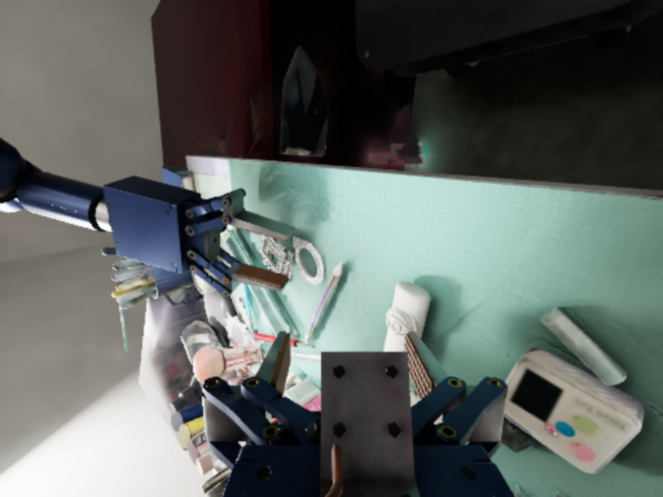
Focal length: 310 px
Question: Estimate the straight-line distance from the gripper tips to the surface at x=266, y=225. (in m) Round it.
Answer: about 0.14 metres

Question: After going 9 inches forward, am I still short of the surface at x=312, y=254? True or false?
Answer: false

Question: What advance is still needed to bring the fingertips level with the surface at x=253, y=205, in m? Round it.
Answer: about 0.18 metres

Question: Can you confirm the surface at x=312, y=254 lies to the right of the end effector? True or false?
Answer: false

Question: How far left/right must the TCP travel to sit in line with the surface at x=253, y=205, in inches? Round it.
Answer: 4 inches left

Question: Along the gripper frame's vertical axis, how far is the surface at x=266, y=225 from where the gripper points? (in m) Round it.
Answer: 0.07 metres up

